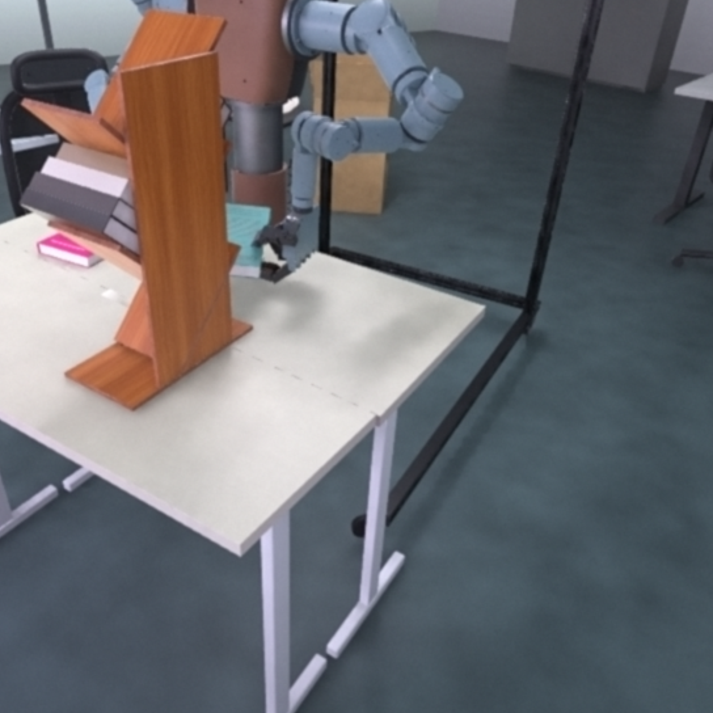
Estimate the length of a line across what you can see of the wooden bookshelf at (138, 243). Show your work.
Actual span ≈ 53.3 cm
Endpoints: (123, 56), (152, 398)
Span in pixels = sqrt((152 - 123)^2 + (398 - 56)^2) = 343 px
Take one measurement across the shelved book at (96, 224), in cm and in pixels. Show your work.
Actual span ≈ 18.7 cm
Endpoints: (23, 195), (137, 241)
Span in pixels = sqrt((137 - 23)^2 + (241 - 195)^2) = 123 px
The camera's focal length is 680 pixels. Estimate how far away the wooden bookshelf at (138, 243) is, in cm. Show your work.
Depth = focal length * actual span / span in pixels = 680 * 53.3 / 343 = 105.7 cm
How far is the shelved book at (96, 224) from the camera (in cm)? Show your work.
Depth = focal length * actual span / span in pixels = 680 * 18.7 / 123 = 103.4 cm
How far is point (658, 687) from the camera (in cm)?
155.6
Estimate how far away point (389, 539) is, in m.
1.90
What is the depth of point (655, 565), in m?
1.85
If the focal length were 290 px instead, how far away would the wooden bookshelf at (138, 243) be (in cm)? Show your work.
Depth = focal length * actual span / span in pixels = 290 * 53.3 / 343 = 45.1 cm
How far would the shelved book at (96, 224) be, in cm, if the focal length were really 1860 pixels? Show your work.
Depth = focal length * actual span / span in pixels = 1860 * 18.7 / 123 = 282.8 cm
